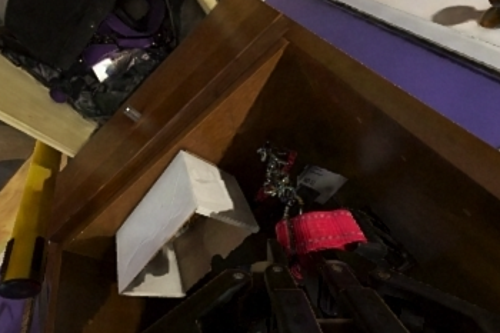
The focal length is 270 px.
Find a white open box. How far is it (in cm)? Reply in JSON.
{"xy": [147, 237], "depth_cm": 26.7}
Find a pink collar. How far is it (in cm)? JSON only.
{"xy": [365, 229], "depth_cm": 14.7}
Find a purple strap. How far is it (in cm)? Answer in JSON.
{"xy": [110, 40], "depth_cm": 44.1}
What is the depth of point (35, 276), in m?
0.483
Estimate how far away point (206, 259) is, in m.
0.320
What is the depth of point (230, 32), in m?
0.261
